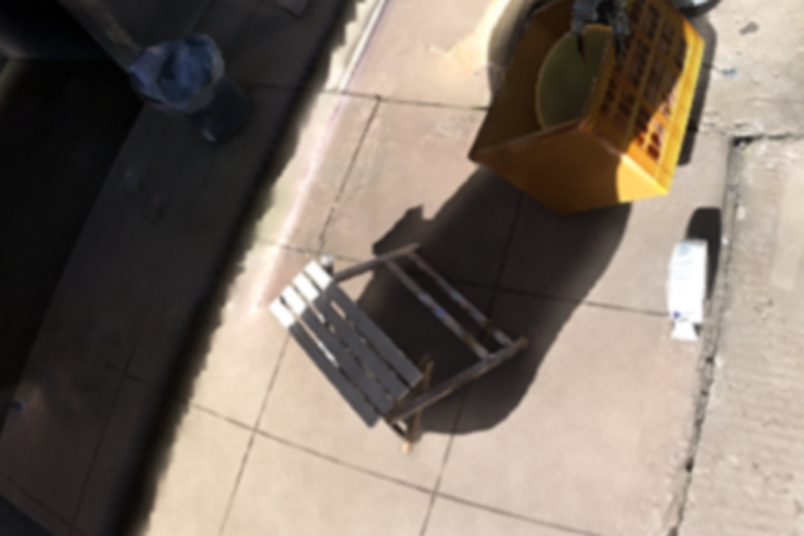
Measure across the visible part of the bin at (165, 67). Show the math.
Physical size ≈ 24.6 cm
Edge pixels: (173, 116), (216, 46)
Size in the image = √((216 − 173)² + (116 − 46)²) = 82 px
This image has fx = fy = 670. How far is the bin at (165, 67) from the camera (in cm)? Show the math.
Distance = focal length × physical size / size in the image = 670 × 24.6 / 82 = 201.0 cm
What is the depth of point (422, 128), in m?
1.863
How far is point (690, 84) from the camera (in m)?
1.429
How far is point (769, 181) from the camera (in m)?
1.466
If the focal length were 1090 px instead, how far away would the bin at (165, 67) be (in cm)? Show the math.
Distance = focal length × physical size / size in the image = 1090 × 24.6 / 82 = 327.0 cm
